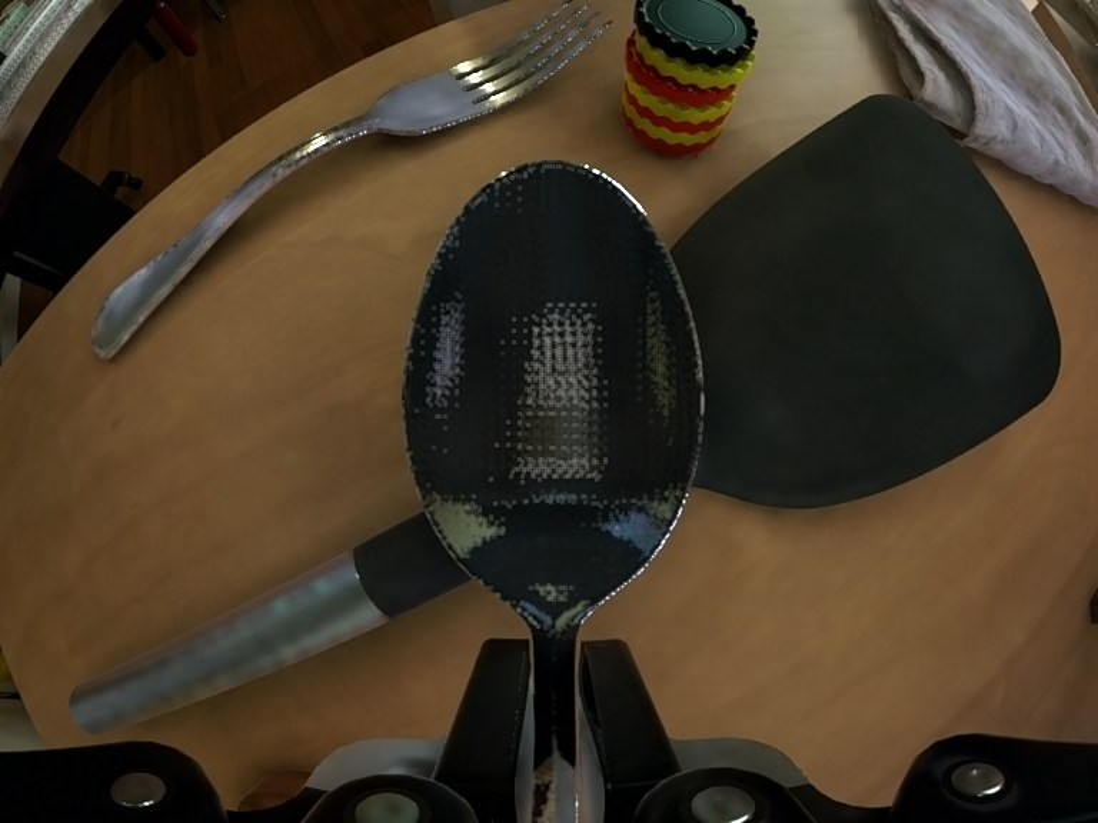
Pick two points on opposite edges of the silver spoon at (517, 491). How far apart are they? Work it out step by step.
Actual span ≈ 3.9 cm
Endpoints: (417, 491), (688, 491)
Apparent span = 688 - 417 = 271 px
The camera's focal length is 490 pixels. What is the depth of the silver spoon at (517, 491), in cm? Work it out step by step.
Depth = focal length × actual span / apparent span = 490 × 3.9 / 271 = 7.1 cm
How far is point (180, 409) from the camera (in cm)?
12.3
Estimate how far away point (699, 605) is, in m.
0.12
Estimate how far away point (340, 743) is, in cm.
11.1
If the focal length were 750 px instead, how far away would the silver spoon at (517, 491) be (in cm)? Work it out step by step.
Depth = focal length × actual span / apparent span = 750 × 3.9 / 271 = 10.8 cm
